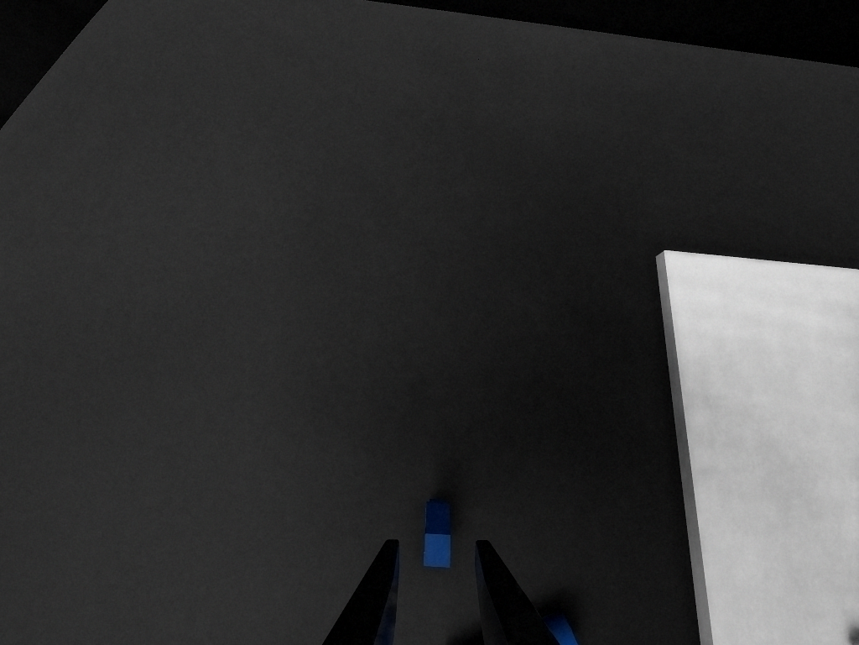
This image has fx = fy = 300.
The blue rectangular block @ 439,547 lies roughly 1 centimeter from the fingertips.
Measured from the fingertips, pixel 322,509 is 6 centimeters away.
To center pixel 288,292 on the tool axis, the gripper moves 8 centimeters to the left and 8 centimeters up.
Pixel 752,538 is located 13 centimeters from the end effector's fingertips.
Ignoring sideways offset, pixel 288,292 is ahead of the fingertips along the gripper's pointing direction by 8 centimeters.
